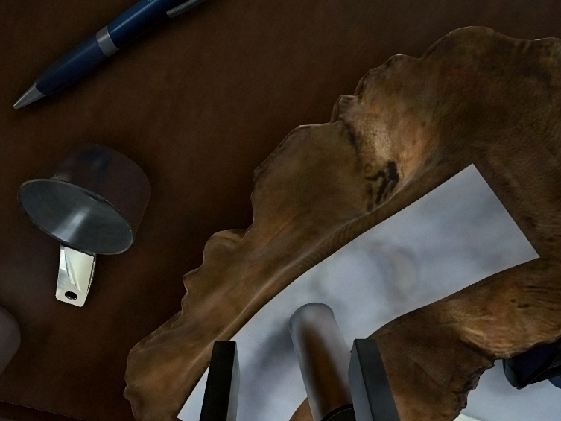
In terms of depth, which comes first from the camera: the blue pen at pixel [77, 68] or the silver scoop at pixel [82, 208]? the blue pen
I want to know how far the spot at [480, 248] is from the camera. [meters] 0.203 meters
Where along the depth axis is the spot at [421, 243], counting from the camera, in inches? 8.0 inches
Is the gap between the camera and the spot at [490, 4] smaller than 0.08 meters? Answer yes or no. no
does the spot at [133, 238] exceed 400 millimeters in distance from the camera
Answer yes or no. no
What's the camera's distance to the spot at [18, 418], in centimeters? 25.2 centimeters
